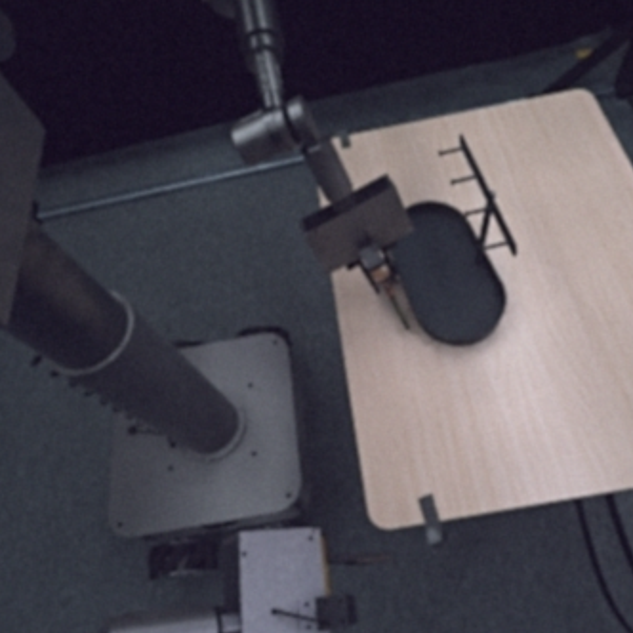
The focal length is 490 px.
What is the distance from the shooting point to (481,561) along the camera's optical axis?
130.1cm

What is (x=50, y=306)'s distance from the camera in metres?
0.674

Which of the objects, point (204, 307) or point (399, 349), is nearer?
point (399, 349)

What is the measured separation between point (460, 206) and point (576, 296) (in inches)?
10.86

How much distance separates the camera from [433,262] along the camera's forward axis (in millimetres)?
900

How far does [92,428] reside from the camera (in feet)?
5.611

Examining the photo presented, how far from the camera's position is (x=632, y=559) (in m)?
0.864

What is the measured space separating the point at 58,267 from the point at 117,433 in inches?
31.41

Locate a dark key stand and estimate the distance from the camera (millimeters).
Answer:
[456, 275], 878 millimeters

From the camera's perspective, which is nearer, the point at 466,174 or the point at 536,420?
the point at 536,420

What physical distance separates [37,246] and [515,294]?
2.364 feet

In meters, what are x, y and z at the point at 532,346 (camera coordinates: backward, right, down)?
(-0.791, 0.359, 0.050)

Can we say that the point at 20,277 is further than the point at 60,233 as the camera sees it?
No

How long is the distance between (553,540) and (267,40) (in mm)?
1360

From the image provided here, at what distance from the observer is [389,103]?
86.29 inches

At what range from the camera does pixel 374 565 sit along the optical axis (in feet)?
4.422

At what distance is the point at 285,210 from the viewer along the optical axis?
2.011 metres

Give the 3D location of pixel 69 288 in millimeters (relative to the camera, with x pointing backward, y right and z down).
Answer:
(-693, -330, -36)
